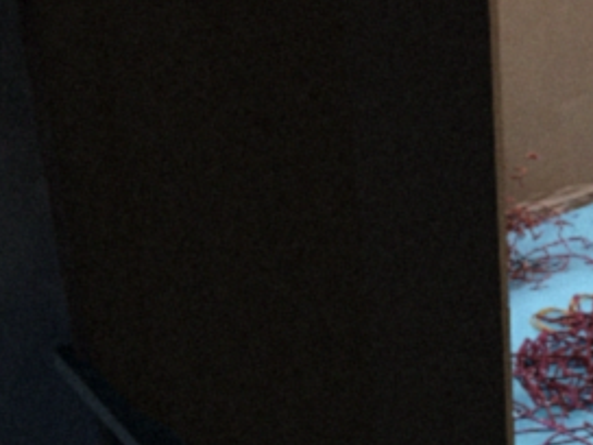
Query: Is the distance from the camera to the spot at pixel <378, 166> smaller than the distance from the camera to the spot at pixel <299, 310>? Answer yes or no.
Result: Yes
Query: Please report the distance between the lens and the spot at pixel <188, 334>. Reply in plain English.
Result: 1.3 m.
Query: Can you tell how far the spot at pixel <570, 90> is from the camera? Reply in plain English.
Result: Estimated at 1.7 m.
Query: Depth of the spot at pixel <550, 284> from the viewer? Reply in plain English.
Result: It's 1.6 m away.
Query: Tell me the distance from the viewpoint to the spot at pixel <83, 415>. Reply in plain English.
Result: Looks like 1.8 m.
